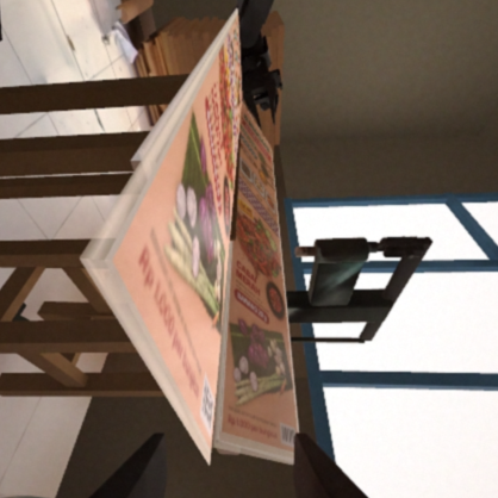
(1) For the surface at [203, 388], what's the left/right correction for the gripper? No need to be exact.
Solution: 1 cm left
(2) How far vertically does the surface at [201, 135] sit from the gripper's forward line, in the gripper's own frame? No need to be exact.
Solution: 9 cm up
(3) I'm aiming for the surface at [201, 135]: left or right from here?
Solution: Left
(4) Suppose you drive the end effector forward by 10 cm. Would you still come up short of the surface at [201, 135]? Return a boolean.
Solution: False
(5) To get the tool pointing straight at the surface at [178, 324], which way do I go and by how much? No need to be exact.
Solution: 1 cm left; 3 cm up
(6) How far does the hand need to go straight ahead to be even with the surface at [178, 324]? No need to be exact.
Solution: About 1 cm
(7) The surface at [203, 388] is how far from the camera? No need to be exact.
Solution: About 11 cm
